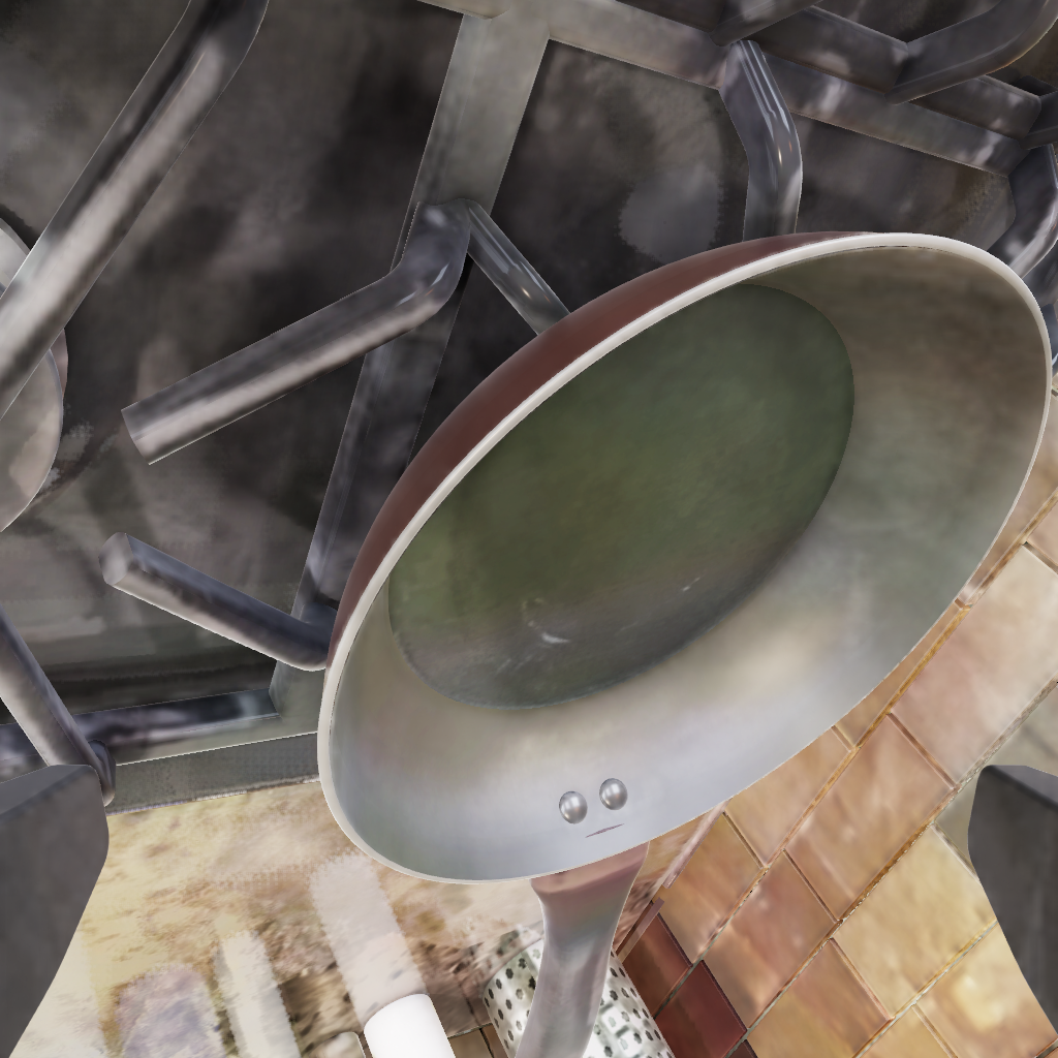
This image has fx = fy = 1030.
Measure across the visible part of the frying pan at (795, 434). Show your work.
Actual size ≈ 19.5 cm
Edge pixels: (403, 873), (925, 234)
Size in the image = sqrt((925 - 403)^2 + (873 - 234)^2) = 825 px
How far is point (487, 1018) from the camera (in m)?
0.644
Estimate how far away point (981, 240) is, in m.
0.384
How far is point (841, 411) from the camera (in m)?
0.287
